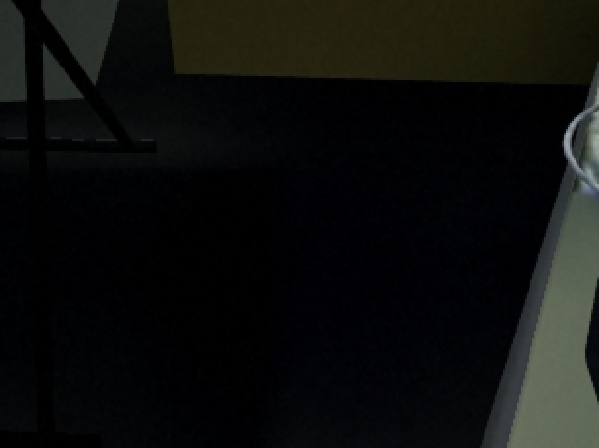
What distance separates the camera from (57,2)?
1.299m

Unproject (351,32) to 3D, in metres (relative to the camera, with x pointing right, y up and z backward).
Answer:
(0.079, 0.296, -1.407)

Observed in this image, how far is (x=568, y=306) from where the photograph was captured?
39.7cm

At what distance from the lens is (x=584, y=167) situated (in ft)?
1.506

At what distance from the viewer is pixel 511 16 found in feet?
4.527

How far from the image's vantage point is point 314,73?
1.465m

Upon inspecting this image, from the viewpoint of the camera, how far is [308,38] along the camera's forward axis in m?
1.417

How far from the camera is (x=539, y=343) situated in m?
0.383

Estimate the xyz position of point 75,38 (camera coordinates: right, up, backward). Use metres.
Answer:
(-0.334, 0.277, -1.345)

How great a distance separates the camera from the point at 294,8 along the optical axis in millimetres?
1379

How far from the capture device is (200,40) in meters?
1.425
